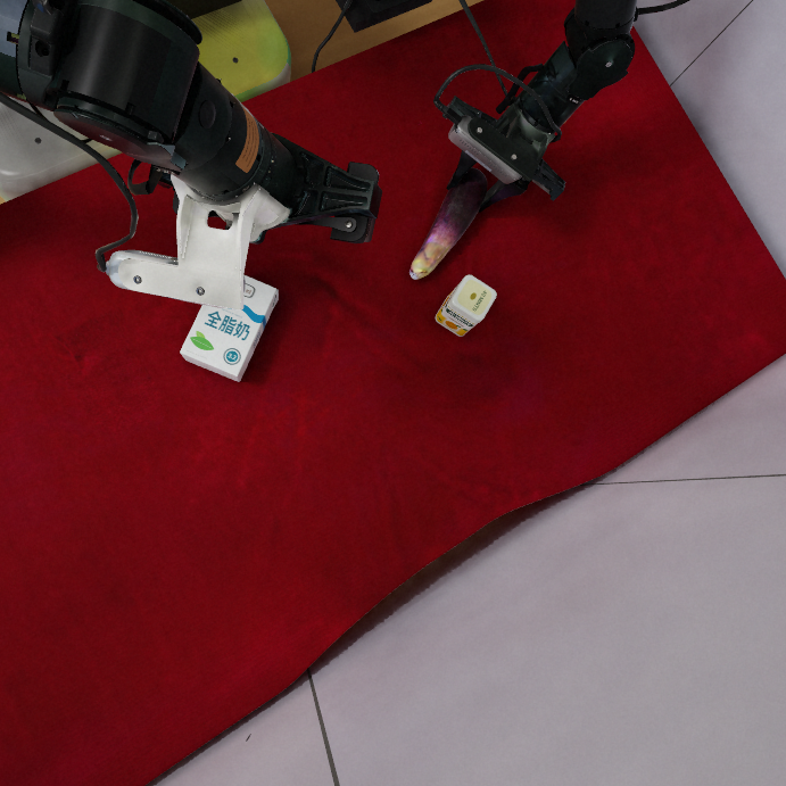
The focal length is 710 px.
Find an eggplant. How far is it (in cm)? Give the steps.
Location: (435, 246)
Endpoints: (425, 276), (478, 170)
Apparent span = sqrt((478 - 425)**2 + (276 - 170)**2) = 119 px
Actual span ~ 14.7 cm
Distance from the camera = focal length * actual span / apparent span = 710 * 14.7 / 119 = 87.7 cm
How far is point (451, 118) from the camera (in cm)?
71.5
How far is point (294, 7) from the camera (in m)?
1.685
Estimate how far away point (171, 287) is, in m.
0.453
